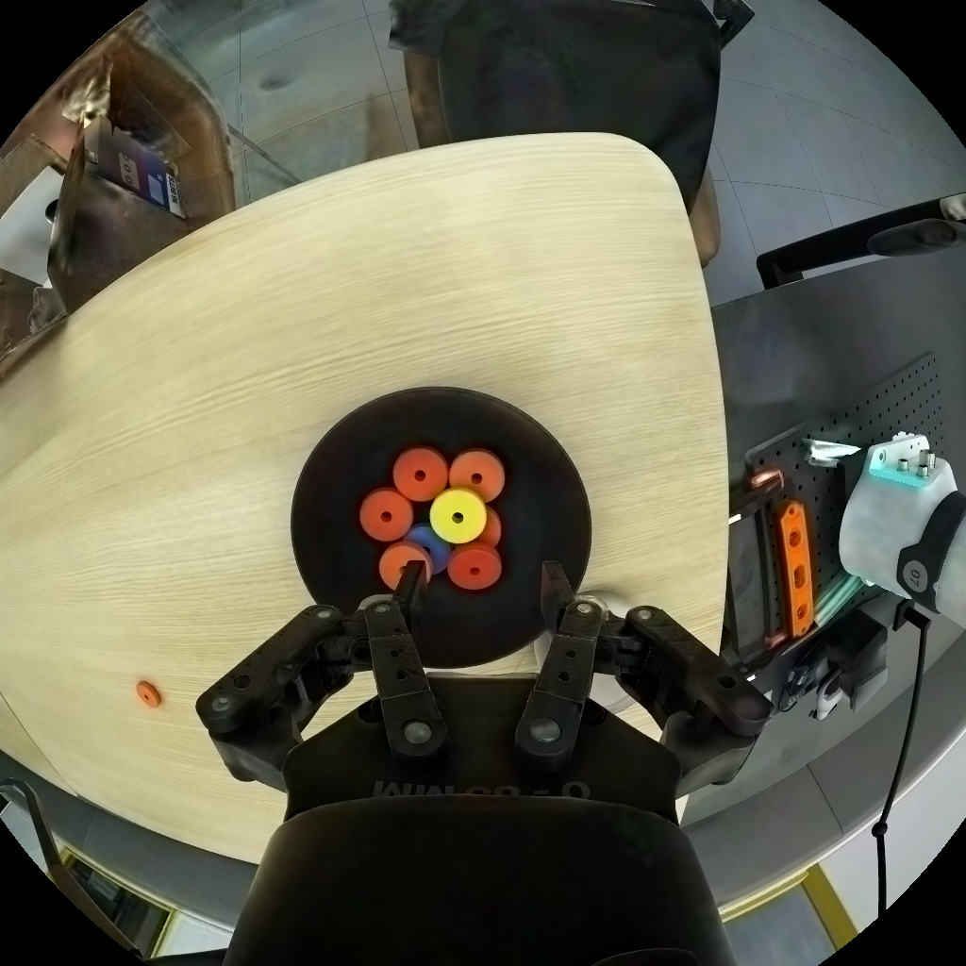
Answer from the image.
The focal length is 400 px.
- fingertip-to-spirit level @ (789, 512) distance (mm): 368
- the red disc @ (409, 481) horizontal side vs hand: left
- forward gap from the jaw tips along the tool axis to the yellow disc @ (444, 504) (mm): 89
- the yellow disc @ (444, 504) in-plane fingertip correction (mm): left by 25; up by 5
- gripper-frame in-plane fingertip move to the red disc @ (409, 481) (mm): left by 48; up by 18
